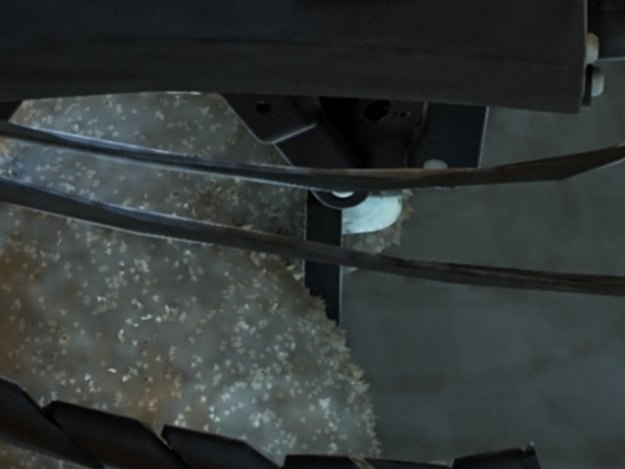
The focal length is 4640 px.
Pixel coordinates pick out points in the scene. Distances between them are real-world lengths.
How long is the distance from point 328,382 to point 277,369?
1.2 centimetres

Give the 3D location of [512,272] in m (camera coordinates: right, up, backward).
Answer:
(0.031, -0.006, -0.708)

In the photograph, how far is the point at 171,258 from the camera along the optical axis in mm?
896

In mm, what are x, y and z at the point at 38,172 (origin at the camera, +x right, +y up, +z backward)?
(-54, 12, -908)

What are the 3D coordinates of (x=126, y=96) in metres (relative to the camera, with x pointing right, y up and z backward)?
(-0.037, 0.027, -0.919)

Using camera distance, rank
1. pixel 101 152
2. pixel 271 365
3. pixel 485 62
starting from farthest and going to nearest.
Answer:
pixel 271 365 > pixel 485 62 > pixel 101 152

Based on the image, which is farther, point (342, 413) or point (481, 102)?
point (342, 413)

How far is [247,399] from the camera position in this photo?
0.883m

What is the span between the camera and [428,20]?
2.454 feet

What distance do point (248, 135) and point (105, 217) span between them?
22.5 centimetres

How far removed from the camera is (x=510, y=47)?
746 millimetres

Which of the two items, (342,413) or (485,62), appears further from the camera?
(342,413)

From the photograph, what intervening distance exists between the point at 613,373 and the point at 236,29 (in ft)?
0.837

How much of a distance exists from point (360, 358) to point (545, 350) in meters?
0.039

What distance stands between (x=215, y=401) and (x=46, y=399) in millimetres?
33

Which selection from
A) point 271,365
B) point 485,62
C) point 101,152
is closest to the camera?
point 101,152

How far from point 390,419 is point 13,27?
24.2cm

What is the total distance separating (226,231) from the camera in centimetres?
70.3

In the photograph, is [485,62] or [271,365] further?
[271,365]

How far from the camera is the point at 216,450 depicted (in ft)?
2.497

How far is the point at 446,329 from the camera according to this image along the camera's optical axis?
98.8cm

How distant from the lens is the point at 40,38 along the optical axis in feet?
2.449

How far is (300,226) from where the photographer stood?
0.939m
